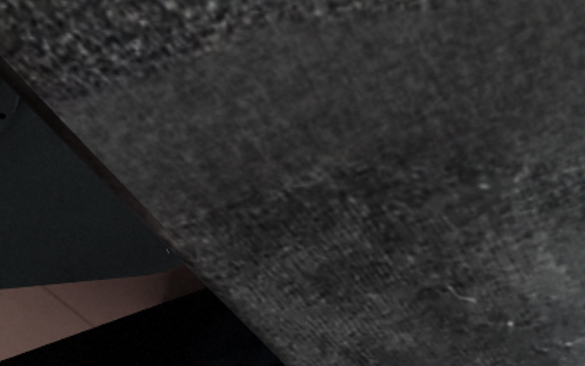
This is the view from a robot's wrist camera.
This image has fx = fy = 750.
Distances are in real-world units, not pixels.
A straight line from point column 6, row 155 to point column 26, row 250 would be 12.4 cm long.
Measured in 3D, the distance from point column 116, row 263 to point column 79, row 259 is 3.7 cm.
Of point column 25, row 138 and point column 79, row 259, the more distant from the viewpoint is point column 79, row 259.
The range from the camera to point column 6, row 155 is 69.5 cm.
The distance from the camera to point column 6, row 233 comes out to 76.2 cm.
